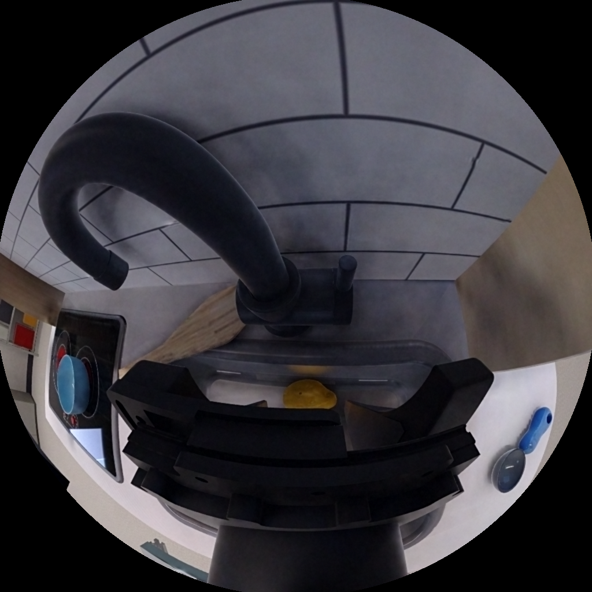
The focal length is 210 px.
[request] Along the approach direction, how far is the spot at [410, 393] past the fingertips in cm?
[reply] 0.6
[request] The spot at [148, 335] - up or down from the tool axis in the wrist image?
[reply] up
[request] what move, relative to the hand itself, reaches the spot at [291, 386]
Answer in cm.
[reply] left 1.2 / up 0.7 / forward 1.4
[request] Compute the lateral displacement of the spot at [410, 393] from the center of the fingertips. Answer in cm.
[reply] right 9.2
[request] Find the left/right offset of the spot at [148, 335] relative to the tips of the gripper. Answer in cm.
[reply] left 14.2
